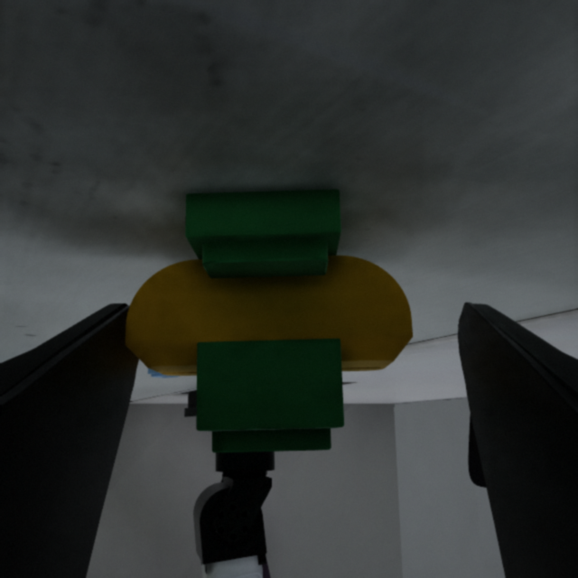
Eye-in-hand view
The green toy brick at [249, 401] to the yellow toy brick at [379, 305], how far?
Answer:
3.6 centimetres
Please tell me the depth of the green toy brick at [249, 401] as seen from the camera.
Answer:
13.2 centimetres
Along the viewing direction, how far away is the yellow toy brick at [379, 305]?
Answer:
13.7 centimetres
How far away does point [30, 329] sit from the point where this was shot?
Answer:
27.7 centimetres
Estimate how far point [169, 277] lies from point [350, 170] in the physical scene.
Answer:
4.9 centimetres
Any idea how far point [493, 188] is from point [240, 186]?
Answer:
5.3 centimetres
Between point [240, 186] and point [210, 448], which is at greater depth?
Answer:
point [210, 448]
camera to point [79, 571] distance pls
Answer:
12.2 centimetres
